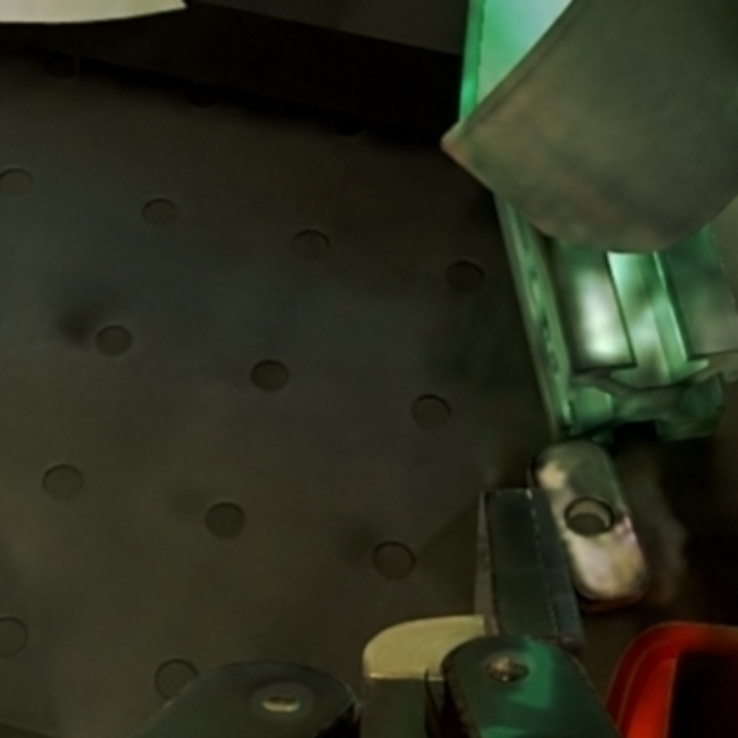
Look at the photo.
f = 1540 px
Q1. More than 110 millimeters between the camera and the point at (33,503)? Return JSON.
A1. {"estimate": true}

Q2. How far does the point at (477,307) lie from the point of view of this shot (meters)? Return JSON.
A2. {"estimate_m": 0.246}

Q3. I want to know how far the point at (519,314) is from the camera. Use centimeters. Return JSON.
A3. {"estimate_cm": 24.6}

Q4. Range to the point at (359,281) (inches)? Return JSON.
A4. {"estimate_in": 9.8}

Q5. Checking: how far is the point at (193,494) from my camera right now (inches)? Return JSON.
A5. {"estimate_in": 9.0}

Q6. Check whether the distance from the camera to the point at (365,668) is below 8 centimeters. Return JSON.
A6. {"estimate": false}

